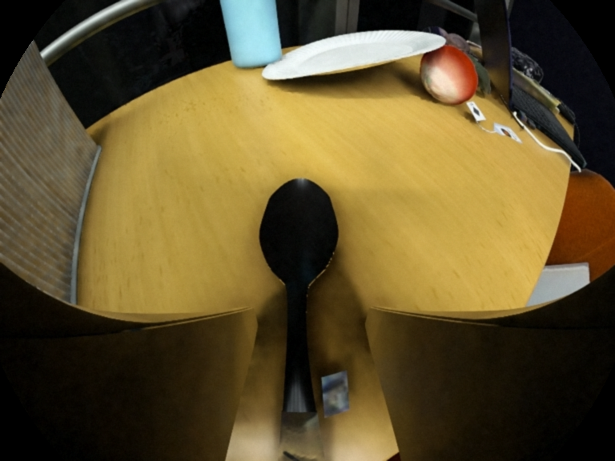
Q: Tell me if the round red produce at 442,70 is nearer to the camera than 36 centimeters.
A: Yes
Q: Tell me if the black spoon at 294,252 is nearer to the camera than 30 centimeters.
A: Yes
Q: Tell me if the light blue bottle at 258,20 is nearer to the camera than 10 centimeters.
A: No
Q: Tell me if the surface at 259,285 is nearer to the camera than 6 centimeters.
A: No
